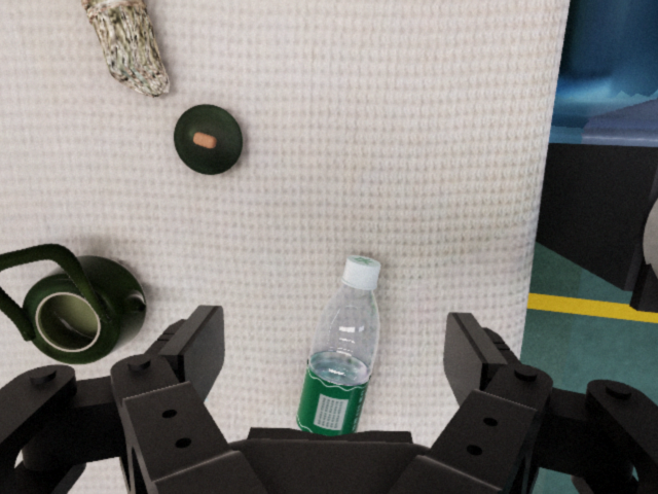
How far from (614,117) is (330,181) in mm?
609

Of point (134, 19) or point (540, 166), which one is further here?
point (540, 166)

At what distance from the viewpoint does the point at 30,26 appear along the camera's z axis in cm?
39.8

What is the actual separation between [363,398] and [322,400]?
0.04 metres

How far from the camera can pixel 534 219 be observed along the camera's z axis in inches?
16.64

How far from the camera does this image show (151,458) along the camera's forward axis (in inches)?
2.72

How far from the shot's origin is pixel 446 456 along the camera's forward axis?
0.07 meters

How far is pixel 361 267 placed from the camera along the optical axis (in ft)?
1.28

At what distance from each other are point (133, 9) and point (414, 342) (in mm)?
387

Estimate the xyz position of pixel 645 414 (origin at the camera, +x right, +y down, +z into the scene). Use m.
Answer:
(0.065, 0.034, 0.090)

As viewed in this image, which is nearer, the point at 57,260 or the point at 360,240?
the point at 57,260

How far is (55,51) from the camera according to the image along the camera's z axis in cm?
40.3

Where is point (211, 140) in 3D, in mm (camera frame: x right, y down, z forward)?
(-100, -91, 389)

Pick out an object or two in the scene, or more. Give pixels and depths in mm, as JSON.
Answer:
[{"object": "dark green teapot lid", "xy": [207, 139], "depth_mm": 389}, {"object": "clear plastic bottle", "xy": [328, 410], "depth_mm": 408}]

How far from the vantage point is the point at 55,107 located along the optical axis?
1.360ft

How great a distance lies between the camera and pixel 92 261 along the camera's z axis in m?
0.42

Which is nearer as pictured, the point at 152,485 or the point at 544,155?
the point at 152,485

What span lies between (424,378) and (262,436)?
410 millimetres
